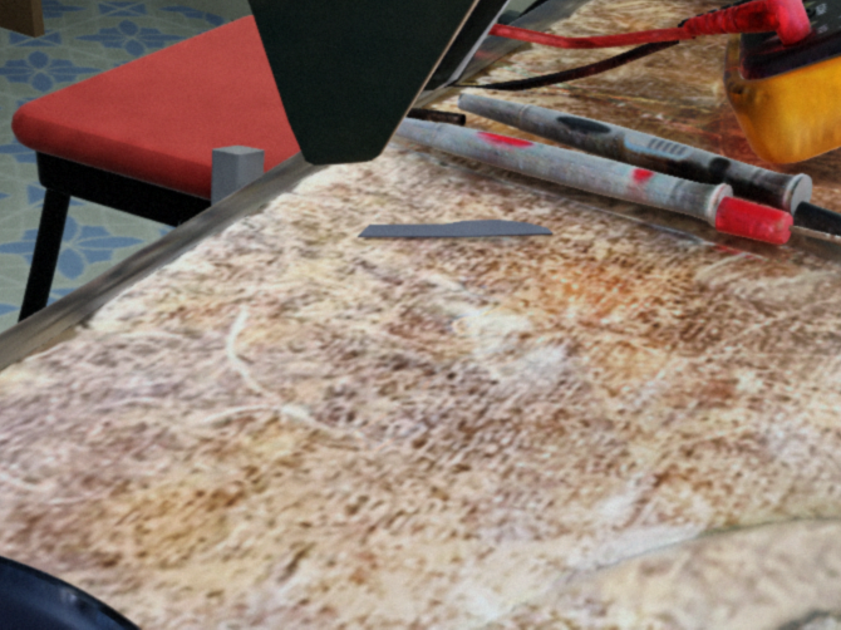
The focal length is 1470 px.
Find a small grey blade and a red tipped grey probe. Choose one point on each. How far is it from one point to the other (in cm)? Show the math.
Small grey blade: pixel (478, 225), depth ≈ 37.6 cm
Red tipped grey probe: pixel (614, 185), depth ≈ 38.6 cm
Difference in the image plane ≈ 3.6 cm
Depth difference = 38.6 - 37.6 = 1.0 cm
Straight-line distance = √(difference in the image plane² + depth difference²) = √(3.6² + 1.0²) = 3.7 cm
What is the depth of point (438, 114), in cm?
43.2
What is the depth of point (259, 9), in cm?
21.5
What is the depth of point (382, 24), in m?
0.214
